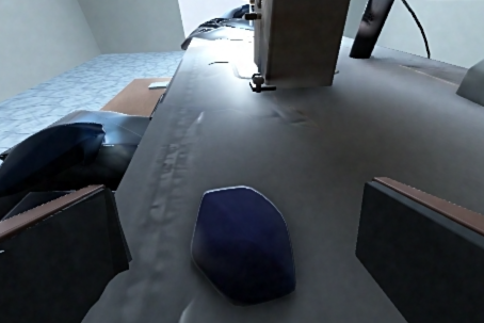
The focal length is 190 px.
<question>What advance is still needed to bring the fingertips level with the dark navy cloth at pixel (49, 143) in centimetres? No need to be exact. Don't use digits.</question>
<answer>Nineteen centimetres.</answer>
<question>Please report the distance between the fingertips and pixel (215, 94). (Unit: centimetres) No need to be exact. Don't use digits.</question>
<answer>Twenty-four centimetres.</answer>
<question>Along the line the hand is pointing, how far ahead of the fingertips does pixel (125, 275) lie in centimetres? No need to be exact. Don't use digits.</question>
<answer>Two centimetres.</answer>
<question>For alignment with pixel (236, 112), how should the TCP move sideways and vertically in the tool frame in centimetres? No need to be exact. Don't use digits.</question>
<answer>Left: one centimetre, up: four centimetres.</answer>
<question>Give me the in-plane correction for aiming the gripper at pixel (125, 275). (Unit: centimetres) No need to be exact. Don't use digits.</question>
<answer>Left: six centimetres, down: four centimetres.</answer>
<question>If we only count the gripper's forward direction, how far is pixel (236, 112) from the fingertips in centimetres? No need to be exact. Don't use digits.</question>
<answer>Eighteen centimetres.</answer>
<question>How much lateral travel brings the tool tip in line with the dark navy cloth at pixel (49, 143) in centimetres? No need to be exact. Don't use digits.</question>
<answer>Left: twenty-four centimetres.</answer>
